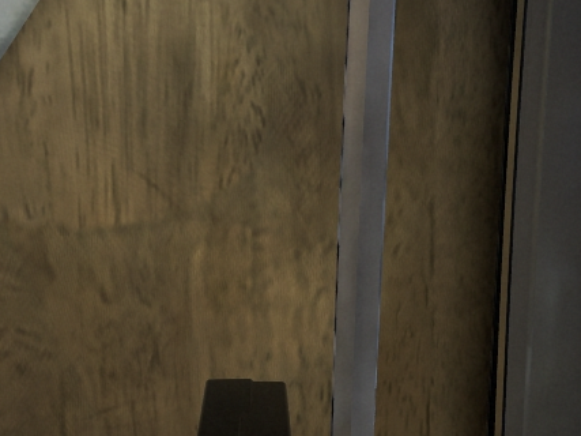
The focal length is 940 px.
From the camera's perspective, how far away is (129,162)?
274mm

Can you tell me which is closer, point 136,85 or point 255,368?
point 136,85

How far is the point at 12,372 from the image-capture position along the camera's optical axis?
10.67 inches

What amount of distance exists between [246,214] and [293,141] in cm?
2.7

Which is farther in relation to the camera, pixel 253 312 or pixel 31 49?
pixel 253 312

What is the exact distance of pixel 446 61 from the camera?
0.308m

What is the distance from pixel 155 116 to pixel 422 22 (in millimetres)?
92

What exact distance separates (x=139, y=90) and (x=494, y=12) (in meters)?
0.121

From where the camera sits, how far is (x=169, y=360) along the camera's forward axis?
0.946ft

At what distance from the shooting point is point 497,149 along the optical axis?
32.0 centimetres

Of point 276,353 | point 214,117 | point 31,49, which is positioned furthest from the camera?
point 276,353

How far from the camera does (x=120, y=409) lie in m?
0.285

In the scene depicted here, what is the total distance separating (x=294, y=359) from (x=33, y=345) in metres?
0.083

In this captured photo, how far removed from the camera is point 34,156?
26.3 centimetres

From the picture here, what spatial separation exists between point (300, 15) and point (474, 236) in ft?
0.318

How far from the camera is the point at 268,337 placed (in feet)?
0.984

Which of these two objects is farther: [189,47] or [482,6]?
[482,6]

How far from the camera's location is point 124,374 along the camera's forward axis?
284mm

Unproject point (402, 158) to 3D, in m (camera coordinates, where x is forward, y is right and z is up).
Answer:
(0.307, 0.036, 0.019)

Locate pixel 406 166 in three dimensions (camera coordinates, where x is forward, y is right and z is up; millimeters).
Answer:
(308, 38, 17)

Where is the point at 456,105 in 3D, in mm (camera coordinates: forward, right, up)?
(312, 54, 37)

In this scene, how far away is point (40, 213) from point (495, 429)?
15.7 centimetres

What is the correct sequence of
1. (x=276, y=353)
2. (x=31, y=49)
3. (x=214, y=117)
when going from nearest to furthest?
(x=31, y=49)
(x=214, y=117)
(x=276, y=353)
